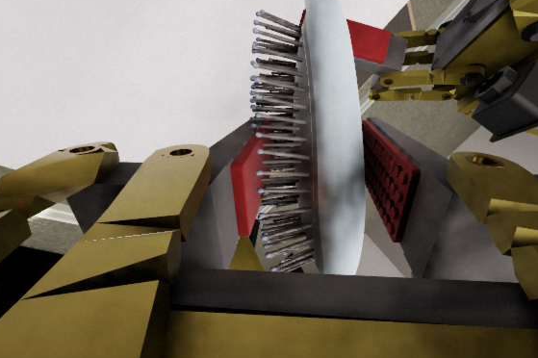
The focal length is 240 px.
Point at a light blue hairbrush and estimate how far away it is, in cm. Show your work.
Pixel: (320, 62)
Opposite edges: (254, 82), (356, 73)
Apparent size = sqrt((356 - 254)^2 + (82 - 73)^2) = 102 px
True size: about 3.3 cm
Depth = focal length * true size / apparent size = 240 * 3.3 / 102 = 7.8 cm
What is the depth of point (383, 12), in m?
0.323
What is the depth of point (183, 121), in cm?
28.7
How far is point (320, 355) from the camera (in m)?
0.018
